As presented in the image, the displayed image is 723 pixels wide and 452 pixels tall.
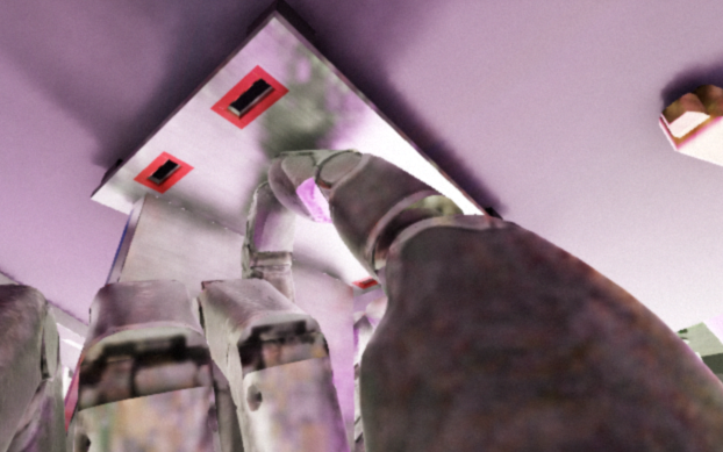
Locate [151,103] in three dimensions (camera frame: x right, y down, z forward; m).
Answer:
(-0.063, -0.037, 0.121)

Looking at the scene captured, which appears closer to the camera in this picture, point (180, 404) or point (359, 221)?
point (180, 404)

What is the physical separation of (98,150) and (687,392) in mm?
160

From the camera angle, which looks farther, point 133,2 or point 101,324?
point 133,2

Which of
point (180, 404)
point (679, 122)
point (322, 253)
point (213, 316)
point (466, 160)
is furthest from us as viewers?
point (322, 253)

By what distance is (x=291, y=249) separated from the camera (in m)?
0.133

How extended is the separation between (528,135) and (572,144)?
17 millimetres

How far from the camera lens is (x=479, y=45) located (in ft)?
0.351

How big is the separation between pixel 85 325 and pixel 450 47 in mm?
290

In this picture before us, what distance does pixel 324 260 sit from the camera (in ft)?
0.586

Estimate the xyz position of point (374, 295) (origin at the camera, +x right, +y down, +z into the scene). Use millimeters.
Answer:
(8, 42, 244)

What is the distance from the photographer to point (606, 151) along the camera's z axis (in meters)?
0.142

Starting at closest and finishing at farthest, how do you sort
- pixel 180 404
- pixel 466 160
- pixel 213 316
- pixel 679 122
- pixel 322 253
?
1. pixel 180 404
2. pixel 213 316
3. pixel 679 122
4. pixel 466 160
5. pixel 322 253

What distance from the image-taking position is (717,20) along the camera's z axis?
0.103m

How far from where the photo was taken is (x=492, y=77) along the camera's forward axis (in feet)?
0.378

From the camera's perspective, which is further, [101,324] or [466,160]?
[466,160]

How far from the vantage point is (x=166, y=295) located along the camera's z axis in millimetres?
68

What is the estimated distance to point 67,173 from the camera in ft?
0.479

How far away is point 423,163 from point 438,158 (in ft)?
0.064

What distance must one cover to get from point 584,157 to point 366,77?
8.5 cm

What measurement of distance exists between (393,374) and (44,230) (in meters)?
0.192

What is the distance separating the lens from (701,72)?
11.5cm

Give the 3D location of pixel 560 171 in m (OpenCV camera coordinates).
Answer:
(0.074, -0.020, 0.151)
